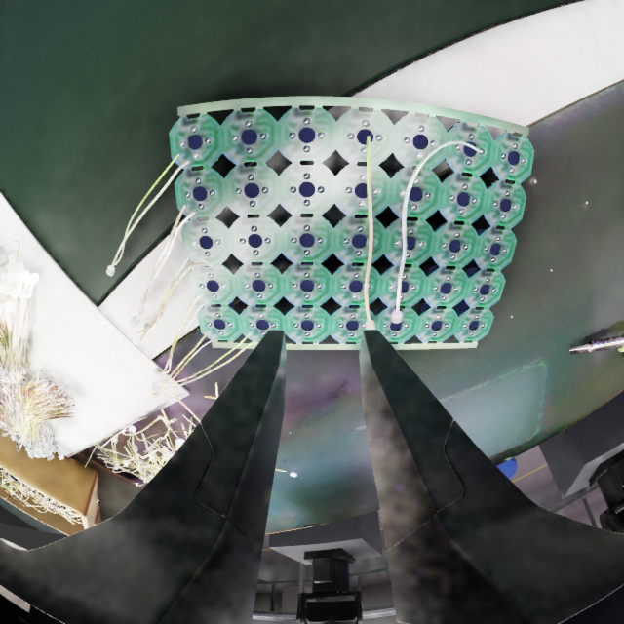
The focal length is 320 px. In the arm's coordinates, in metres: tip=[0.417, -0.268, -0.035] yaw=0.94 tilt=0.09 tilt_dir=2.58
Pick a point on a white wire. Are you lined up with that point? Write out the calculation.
White wire: pixel (395, 319)
Spot straight below the gripper: (320, 275)
Offset right in the image ≈ 0.030 m
Offset up in the image ≈ -0.017 m
Image right, in the arm's axes = (cos(yaw), sin(yaw)) = (cos(0.94), sin(0.94)) = (0.590, 0.808)
Image up, in the arm's axes = (-sin(yaw), cos(yaw)) = (-0.808, 0.590)
Move = offset right × image right + offset up × image up = 0.030 × (0.590, 0.808) + (-0.017) × (-0.808, 0.590) = (0.031, 0.014) m
New position = tip + move = (0.417, -0.268) + (0.031, 0.014) = (0.448, -0.254) m
Length of the move = √(0.031² + 0.014²) = 0.034 m
Lined up (within 0.02 m)? 0.034 ≥ 0.02, so no
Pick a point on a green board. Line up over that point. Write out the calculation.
Green board: pixel (317, 184)
Spot straight below the gripper: (320, 275)
Offset right in the image ≈ -0.001 m
Offset up in the image ≈ 0.034 m
Image right, in the arm's axes = (cos(yaw), sin(yaw)) = (cos(0.94), sin(0.94)) = (0.590, 0.808)
Image up, in the arm's axes = (-sin(yaw), cos(yaw)) = (-0.808, 0.590)
Move = offset right × image right + offset up × image up = -0.001 × (0.590, 0.808) + 0.034 × (-0.808, 0.590) = (-0.028, 0.019) m
New position = tip + move = (0.417, -0.268) + (-0.028, 0.019) = (0.389, -0.249) m
Length of the move = √((-0.028)² + 0.019²) = 0.034 m
Lined up before moving (within 0.02 m)? 0.034 ≥ 0.02, so no
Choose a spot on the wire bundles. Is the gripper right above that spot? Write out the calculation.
Wire bundles: pixel (32, 406)
Spot straight below the gripper: (320, 275)
Offset right in the image ≈ -0.210 m
Offset up in the image ≈ -0.097 m
Image right, in the arm's axes = (cos(yaw), sin(yaw)) = (cos(0.94), sin(0.94)) = (0.590, 0.808)
Image up, in the arm's axes = (-sin(yaw), cos(yaw)) = (-0.808, 0.590)
Move = offset right × image right + offset up × image up = -0.210 × (0.590, 0.808) + (-0.097) × (-0.808, 0.590) = (-0.046, -0.227) m
New position = tip + move = (0.417, -0.268) + (-0.046, -0.227) = (0.371, -0.495) m
Length of the move = √((-0.046)² + (-0.227)²) = 0.232 m
Lined up (within 0.02 m)? 0.232 ≥ 0.02, so no
